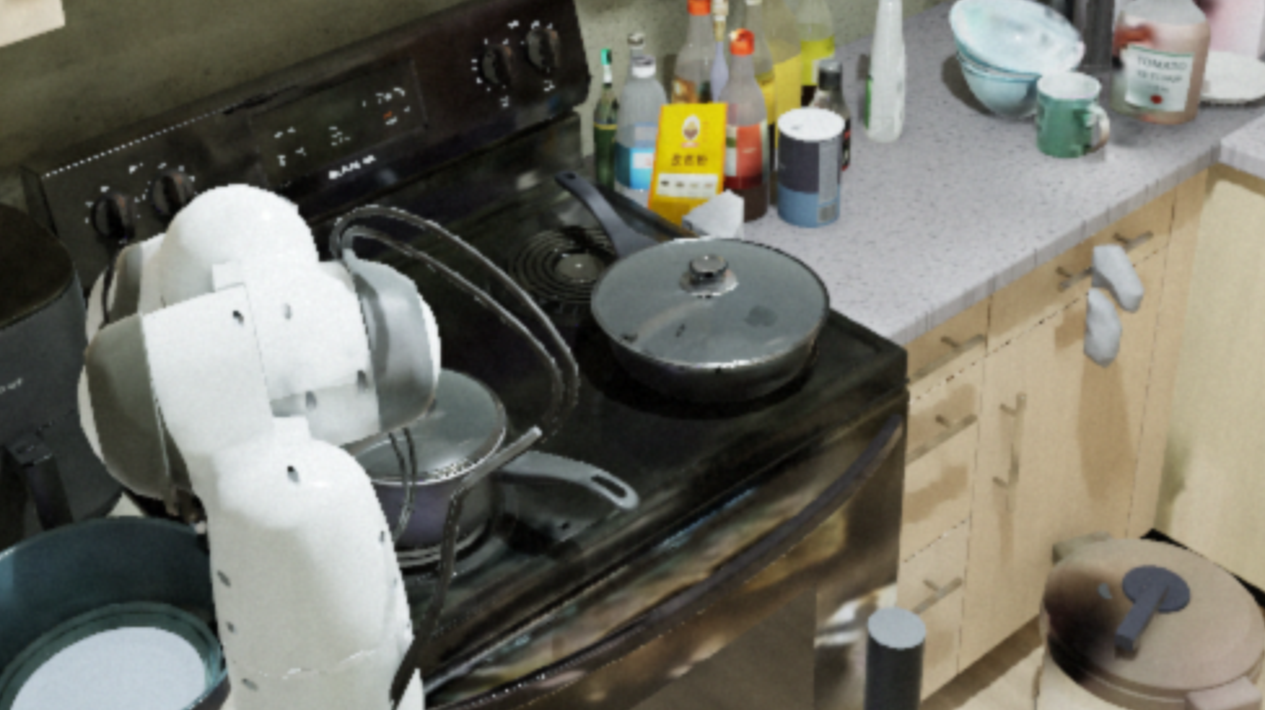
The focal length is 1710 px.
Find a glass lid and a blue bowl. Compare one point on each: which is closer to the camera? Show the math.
Glass lid: pixel (740, 307), depth ~ 189.1 cm
Blue bowl: pixel (128, 566), depth ~ 168.9 cm
Comparison: 168.9 < 189.1
Answer: blue bowl
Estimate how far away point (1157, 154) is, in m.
2.41
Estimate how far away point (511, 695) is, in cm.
163.7
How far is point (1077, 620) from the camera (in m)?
2.41
